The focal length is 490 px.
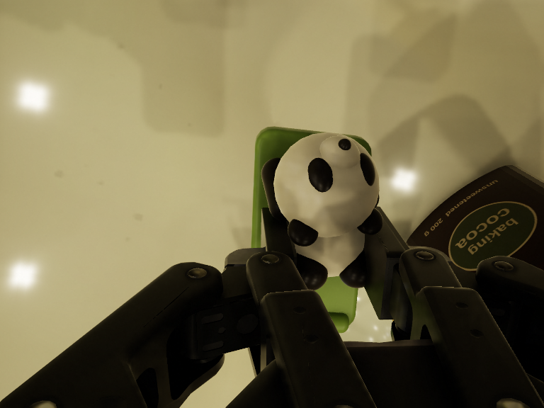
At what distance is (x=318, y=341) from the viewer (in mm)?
88

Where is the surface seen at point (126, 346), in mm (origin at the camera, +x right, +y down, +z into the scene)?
(-28, 27, 94)

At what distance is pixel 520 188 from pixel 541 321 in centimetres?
18.2

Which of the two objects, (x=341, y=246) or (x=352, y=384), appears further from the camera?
(x=341, y=246)

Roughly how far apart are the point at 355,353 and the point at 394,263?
4.6cm

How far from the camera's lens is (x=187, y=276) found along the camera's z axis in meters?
0.12

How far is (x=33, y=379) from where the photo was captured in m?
0.08

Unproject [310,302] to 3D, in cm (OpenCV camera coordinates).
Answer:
(0.8, 2.0, 10.0)

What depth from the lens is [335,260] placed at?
0.511ft

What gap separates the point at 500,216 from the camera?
0.892ft

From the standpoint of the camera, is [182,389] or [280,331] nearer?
[280,331]

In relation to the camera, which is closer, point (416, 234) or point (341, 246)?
point (341, 246)

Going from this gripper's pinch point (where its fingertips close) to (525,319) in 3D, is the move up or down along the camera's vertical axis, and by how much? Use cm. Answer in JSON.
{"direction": "down", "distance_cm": 2.0}

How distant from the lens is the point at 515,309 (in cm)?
12.2

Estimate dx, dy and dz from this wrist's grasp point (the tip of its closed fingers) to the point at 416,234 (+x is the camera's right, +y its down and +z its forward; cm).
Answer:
(7.8, 1.0, 14.7)

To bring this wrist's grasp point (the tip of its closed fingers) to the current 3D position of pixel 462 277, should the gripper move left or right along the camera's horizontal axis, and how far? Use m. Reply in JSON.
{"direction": "right", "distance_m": 0.033}

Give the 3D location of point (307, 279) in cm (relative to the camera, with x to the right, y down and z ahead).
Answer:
(1.1, 2.4, 15.5)

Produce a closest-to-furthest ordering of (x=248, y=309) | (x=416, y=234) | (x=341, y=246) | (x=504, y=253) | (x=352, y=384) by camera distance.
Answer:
(x=352, y=384) → (x=248, y=309) → (x=341, y=246) → (x=504, y=253) → (x=416, y=234)

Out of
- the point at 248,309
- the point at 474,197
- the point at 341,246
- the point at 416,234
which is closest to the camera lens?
the point at 248,309

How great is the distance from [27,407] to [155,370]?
2.8 centimetres

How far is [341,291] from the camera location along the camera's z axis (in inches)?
7.46

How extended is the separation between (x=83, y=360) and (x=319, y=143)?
3.13 inches

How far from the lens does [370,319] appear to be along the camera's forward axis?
335mm

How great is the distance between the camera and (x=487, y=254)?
258mm

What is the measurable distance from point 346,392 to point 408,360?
2.2 cm

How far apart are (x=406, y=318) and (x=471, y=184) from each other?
8.17 inches

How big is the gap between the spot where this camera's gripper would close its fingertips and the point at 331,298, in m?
0.03
